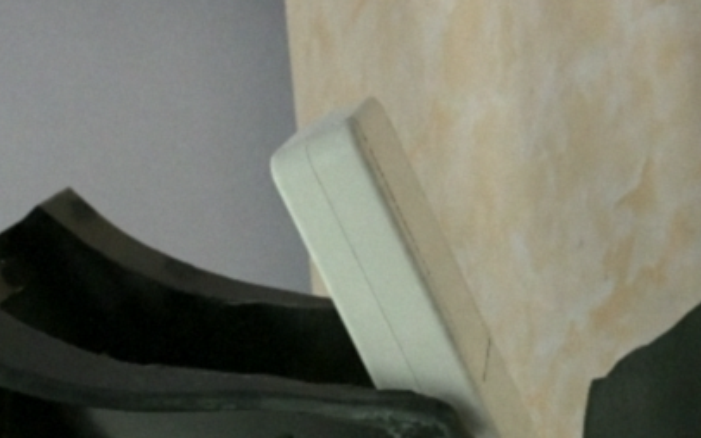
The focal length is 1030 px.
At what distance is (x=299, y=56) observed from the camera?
2.704ft

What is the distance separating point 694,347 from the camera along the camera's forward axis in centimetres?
7.6

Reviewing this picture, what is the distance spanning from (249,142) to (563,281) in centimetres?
52.5

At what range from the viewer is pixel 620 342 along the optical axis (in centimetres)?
37.1

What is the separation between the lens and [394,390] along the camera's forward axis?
0.21 m

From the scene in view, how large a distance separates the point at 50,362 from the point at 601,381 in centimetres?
14.3

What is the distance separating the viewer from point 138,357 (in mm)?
266

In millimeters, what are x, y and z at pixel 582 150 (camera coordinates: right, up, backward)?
(85, 25, -393)

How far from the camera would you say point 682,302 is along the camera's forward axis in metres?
0.34

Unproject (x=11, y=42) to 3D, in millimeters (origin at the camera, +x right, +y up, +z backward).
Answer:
(-295, 155, -871)

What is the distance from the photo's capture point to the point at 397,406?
20.4 cm

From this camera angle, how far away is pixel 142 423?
0.710 ft

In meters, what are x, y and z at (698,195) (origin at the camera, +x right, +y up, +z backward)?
(0.105, 0.007, -0.327)

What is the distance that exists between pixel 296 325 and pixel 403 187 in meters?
0.05

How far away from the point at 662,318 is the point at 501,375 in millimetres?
133

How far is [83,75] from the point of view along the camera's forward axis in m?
0.88

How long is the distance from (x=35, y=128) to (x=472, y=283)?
0.49 metres
